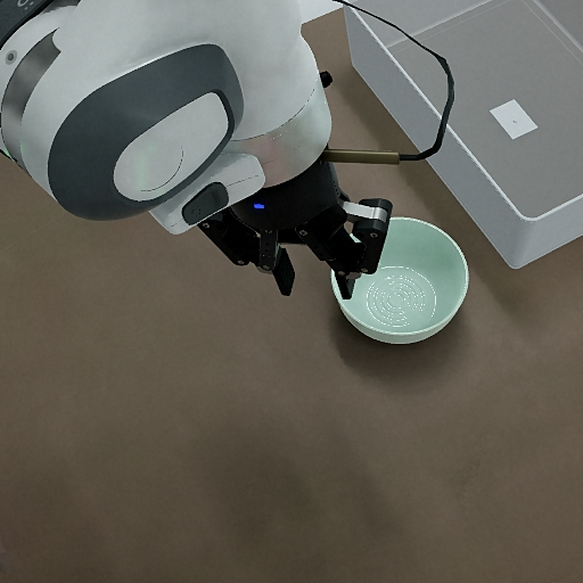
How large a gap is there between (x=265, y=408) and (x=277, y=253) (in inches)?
7.60

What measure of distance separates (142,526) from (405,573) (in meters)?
0.22

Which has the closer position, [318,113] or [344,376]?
[318,113]

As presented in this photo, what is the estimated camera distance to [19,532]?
0.85m

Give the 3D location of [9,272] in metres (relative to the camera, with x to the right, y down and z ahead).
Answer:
(-0.269, -0.018, 0.974)

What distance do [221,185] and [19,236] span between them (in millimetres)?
453

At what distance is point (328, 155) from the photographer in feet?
2.09

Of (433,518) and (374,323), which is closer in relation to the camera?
(433,518)

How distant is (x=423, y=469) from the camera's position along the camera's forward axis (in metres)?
0.86

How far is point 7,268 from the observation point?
38.44 inches

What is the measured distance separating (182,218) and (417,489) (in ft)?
1.19

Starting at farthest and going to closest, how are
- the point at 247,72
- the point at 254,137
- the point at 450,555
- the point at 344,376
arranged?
the point at 344,376 → the point at 450,555 → the point at 254,137 → the point at 247,72

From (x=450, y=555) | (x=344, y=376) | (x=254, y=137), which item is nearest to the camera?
(x=254, y=137)

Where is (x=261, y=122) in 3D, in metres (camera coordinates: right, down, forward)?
(-0.017, -0.095, 0.574)

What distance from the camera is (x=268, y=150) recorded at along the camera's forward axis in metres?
0.59

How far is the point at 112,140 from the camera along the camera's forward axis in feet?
1.61

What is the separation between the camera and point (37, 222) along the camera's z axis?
1.00 meters

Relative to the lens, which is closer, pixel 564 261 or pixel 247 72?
pixel 247 72

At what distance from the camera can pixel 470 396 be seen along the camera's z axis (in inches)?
34.99

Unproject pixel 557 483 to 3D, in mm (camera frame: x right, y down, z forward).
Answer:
(221, 159, 847)

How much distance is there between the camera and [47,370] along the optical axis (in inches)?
36.25

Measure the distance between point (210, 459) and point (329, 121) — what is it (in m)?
0.36
